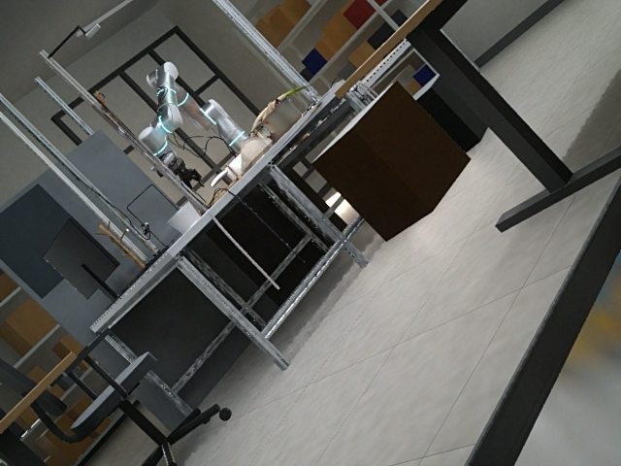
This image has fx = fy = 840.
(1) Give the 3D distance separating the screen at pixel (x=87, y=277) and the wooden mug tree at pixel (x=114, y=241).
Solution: around 0.48 metres
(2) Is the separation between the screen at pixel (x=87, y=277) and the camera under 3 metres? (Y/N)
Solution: N
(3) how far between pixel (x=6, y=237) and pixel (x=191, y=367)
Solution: around 1.25 metres
